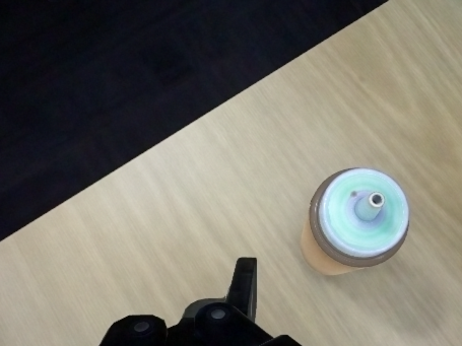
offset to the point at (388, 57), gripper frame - 2 inches to the right, then 4 inches up, then 9 inches forward
